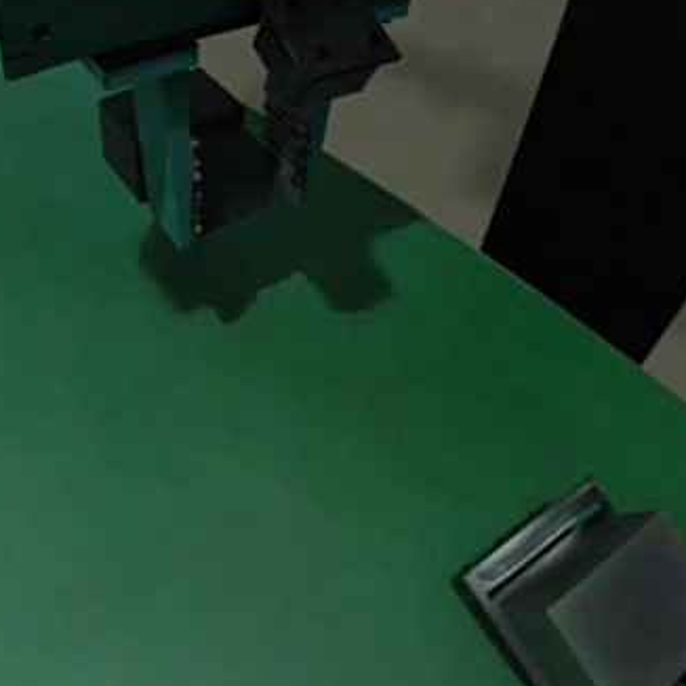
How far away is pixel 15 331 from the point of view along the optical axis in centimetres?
32.5

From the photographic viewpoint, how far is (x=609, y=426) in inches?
13.38

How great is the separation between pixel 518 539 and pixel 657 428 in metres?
0.15

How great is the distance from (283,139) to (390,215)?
0.14 m

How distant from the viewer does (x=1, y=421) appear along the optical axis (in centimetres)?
29.7

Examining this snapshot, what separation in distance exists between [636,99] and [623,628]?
304 mm

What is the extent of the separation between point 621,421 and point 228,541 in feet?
0.61

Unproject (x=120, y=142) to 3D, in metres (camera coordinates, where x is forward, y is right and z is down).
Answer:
(0.274, -0.080, -0.075)

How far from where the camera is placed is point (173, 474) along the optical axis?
0.29 metres

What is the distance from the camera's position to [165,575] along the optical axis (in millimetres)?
269

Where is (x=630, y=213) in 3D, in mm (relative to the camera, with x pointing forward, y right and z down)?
(440, 170, -78)

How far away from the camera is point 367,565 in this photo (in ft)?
0.93

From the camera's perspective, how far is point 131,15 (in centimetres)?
17.0

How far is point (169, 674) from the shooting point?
0.25 metres

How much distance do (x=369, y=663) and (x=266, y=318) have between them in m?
0.16

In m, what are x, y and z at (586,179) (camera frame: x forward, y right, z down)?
(0.448, 0.145, -0.098)

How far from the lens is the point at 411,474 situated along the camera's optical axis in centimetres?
31.0
